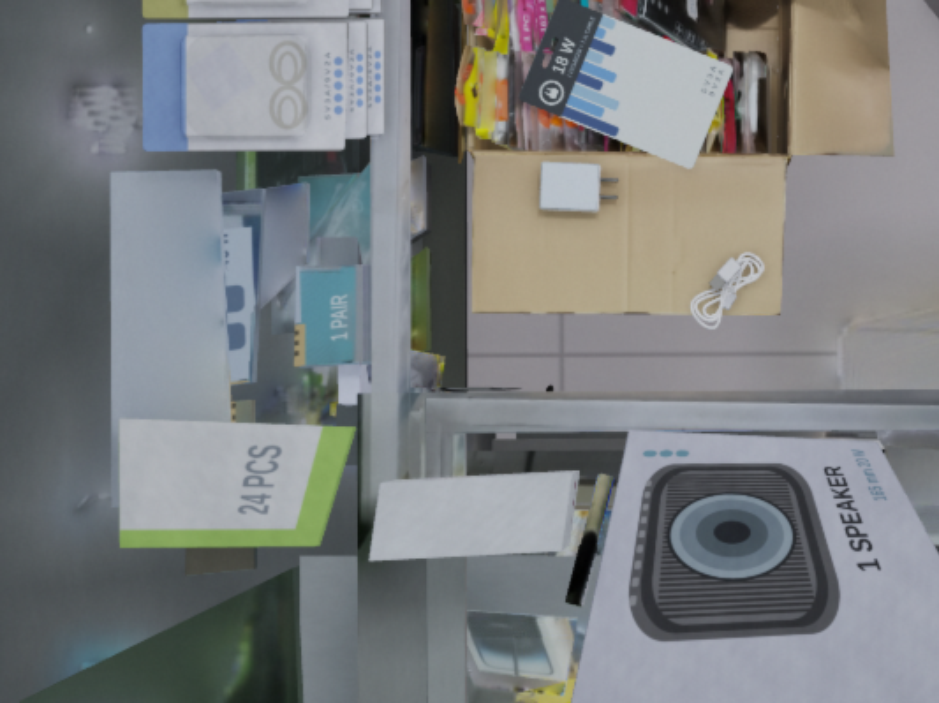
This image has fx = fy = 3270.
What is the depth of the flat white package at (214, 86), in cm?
306.2
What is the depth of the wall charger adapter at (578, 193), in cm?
319.9
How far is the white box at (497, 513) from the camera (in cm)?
292.5
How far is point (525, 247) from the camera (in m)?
3.198
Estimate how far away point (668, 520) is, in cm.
302.7
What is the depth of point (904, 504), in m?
3.017
